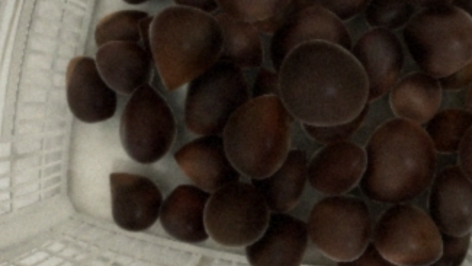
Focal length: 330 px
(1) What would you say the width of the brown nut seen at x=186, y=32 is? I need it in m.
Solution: Around 0.049 m
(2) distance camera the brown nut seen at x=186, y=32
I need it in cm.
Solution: Around 19.3 cm
